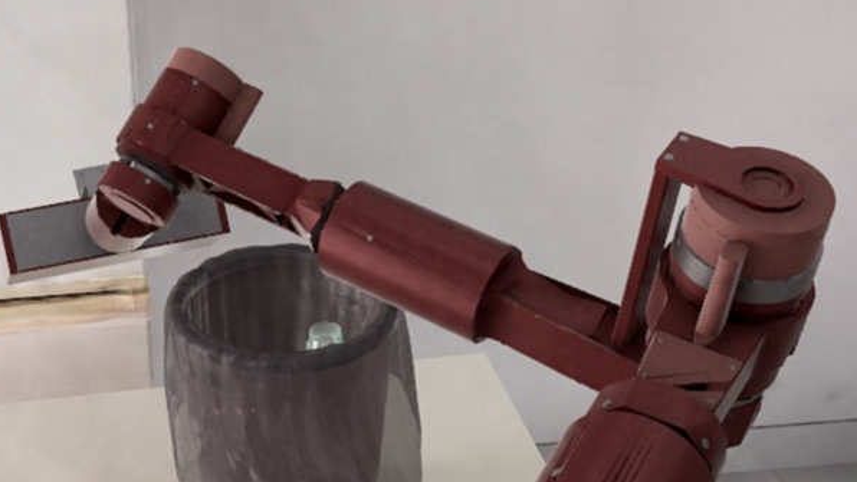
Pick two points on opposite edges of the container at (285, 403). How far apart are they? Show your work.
True span ~ 21.1 cm
Edges: (168, 413), (416, 393)
Span in the image = sqrt((416 - 168)**2 + (413 - 393)**2) = 249 px
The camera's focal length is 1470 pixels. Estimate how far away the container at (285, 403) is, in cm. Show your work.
Depth = focal length * true span / span in the image = 1470 * 21.1 / 249 = 124.6 cm
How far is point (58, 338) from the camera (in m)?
1.691
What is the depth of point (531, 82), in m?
2.265
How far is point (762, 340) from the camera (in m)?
0.708
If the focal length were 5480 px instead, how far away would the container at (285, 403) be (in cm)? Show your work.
Depth = focal length * true span / span in the image = 5480 * 21.1 / 249 = 464.4 cm
